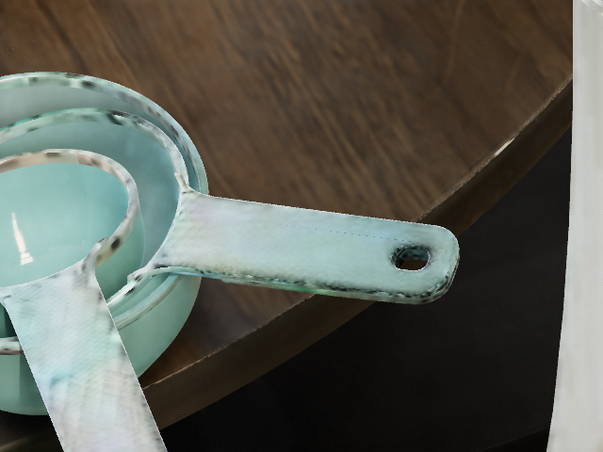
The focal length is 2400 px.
<question>What distance separates the spot at pixel (64, 379) from the camera? Round it.</question>
<answer>57 centimeters</answer>
<question>Distance to the spot at pixel (512, 85) exceeds distance to the spot at pixel (598, 165) by how much? Round it.</question>
<answer>38 centimeters</answer>
<question>which of the spot at pixel (566, 235) and the spot at pixel (67, 33) does the camera see from farther away</question>
<answer>The spot at pixel (566, 235)</answer>
